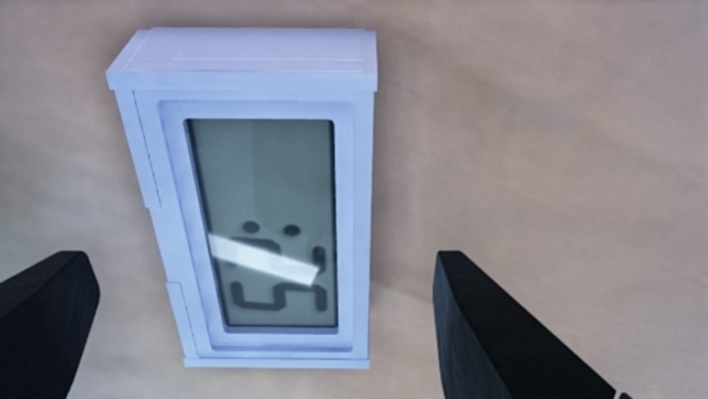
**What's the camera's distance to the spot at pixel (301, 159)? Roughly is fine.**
Its depth is about 0.09 metres.

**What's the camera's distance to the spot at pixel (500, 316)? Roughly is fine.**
Its depth is about 0.07 metres.

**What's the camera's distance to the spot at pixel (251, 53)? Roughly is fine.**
Its depth is about 0.08 metres.

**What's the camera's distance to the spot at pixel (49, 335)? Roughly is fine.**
Its depth is about 0.08 metres.

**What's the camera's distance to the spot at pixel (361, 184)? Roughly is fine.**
Its depth is about 0.09 metres.

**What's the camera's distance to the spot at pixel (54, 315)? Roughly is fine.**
Its depth is about 0.08 metres.

